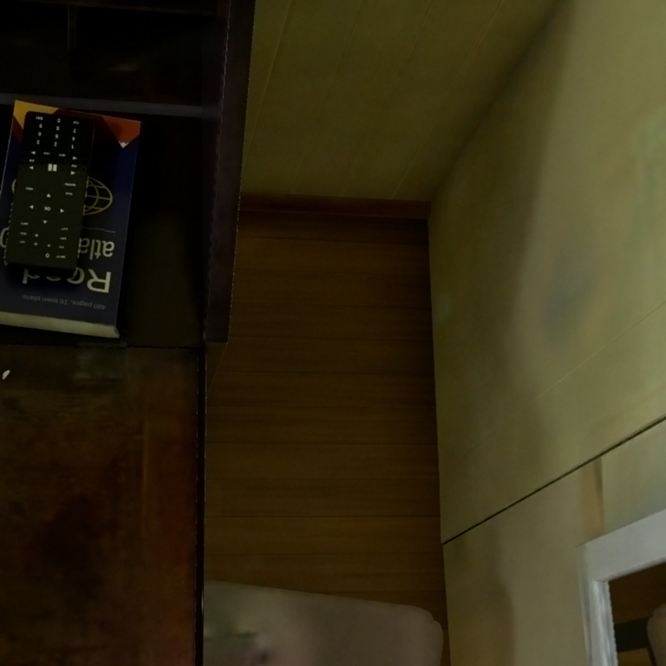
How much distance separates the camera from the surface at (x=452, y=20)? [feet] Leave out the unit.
4.9
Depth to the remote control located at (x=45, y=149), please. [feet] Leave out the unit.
3.2
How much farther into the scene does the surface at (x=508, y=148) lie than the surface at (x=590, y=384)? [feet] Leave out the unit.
1.0
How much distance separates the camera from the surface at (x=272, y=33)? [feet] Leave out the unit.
5.0
